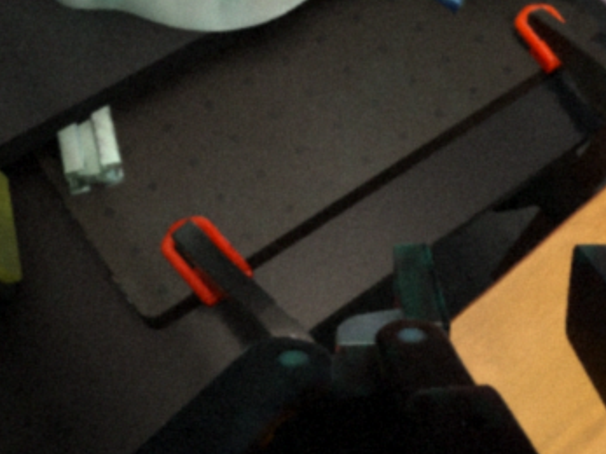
- What distance separates the point at (23, 194) from the camera? A rough figure will do.
- ~44cm
- Next, the distance between the point at (266, 330) and the point at (23, 147). A rough figure will do.
- ~15cm
- whats closer to the camera the point at (23, 147) or the point at (577, 308)
- The point at (577, 308)
- Checking: how far is the point at (203, 276) from my camera right now? A rough figure will do.
- ~41cm
- How far does the camera sit from the point at (390, 4)? A rough figure will do.
- ~48cm
- I want to know how far the point at (103, 322) is from the camera. A rough figure will do.
- ~42cm
